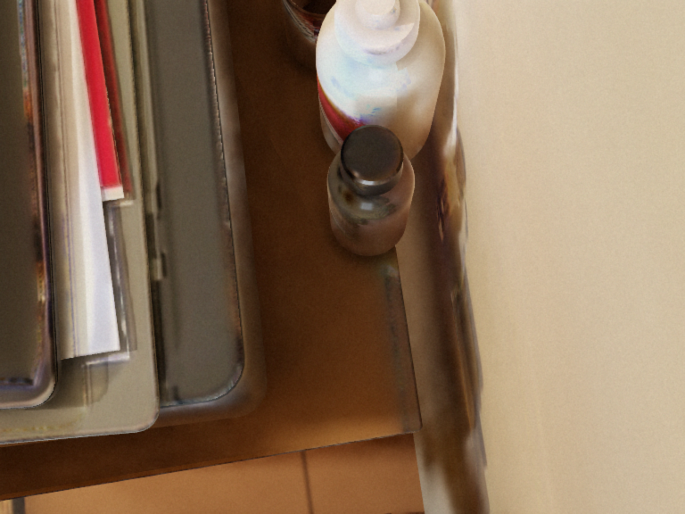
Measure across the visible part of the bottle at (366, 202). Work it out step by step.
Physical span ≈ 4.3 cm
Edges: (329, 202), (410, 204)
Apparent span = √((410 − 329)² + (204 − 202)²) = 81 px
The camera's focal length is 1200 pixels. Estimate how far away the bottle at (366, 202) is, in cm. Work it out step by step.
Distance from the camera = focal length × physical span ÷ apparent span = 1200 × 4.3 ÷ 81 = 63.7 cm
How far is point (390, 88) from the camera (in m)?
0.599
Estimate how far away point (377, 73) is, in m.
0.592
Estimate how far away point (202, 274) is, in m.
0.571
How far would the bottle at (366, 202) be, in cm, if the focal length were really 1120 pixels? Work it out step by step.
Distance from the camera = focal length × physical span ÷ apparent span = 1120 × 4.3 ÷ 81 = 59.5 cm
